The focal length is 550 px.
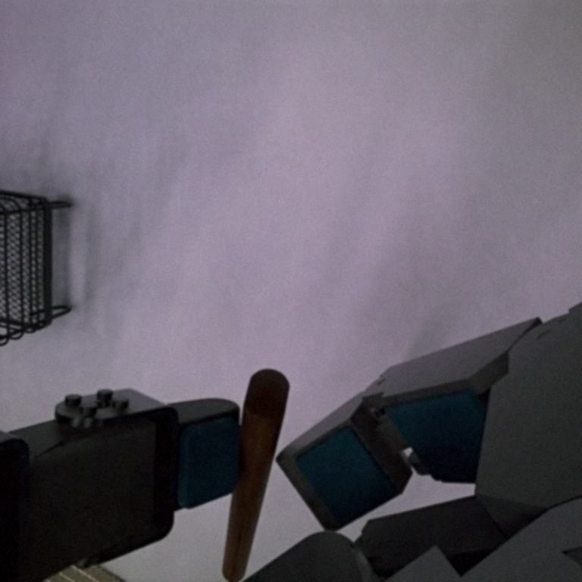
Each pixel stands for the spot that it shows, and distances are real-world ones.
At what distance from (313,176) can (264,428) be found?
180 mm

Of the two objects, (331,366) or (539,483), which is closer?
(539,483)

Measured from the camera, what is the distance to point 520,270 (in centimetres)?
27.8

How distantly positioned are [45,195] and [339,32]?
19.9cm

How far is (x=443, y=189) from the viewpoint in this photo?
278 mm

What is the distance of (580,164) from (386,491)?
0.652 feet

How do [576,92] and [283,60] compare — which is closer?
[576,92]

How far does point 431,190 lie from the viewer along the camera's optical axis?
0.918 ft

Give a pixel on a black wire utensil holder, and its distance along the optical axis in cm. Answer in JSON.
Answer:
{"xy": [46, 248], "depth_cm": 30.9}

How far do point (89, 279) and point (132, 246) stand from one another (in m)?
0.038

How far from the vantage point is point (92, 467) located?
120 mm

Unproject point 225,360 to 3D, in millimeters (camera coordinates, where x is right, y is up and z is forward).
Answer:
(-40, -42, 332)

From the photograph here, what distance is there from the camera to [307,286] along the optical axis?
0.308m

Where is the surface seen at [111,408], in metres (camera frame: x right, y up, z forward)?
(-0.043, -0.028, 0.130)

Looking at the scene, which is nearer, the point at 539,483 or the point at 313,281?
the point at 539,483

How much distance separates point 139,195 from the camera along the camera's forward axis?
0.320 metres

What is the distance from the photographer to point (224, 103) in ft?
0.970

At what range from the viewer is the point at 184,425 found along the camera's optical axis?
0.140m

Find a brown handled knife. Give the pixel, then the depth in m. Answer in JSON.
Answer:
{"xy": [261, 423], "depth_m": 0.141}
